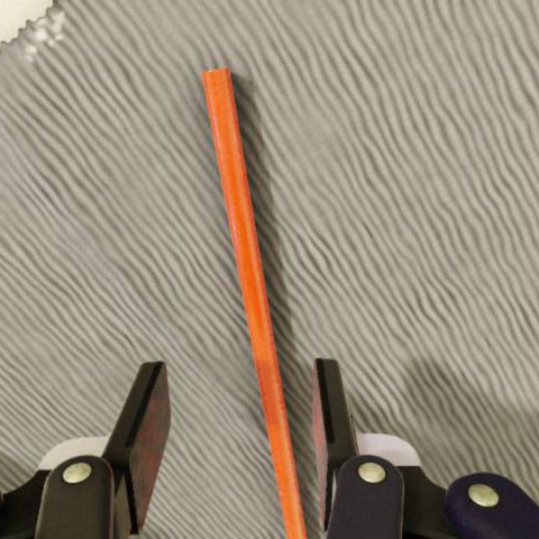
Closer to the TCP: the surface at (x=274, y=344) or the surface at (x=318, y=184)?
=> the surface at (x=274, y=344)
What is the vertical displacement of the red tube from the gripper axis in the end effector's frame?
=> 2.6 in up
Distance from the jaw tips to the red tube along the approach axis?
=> 1.0 in
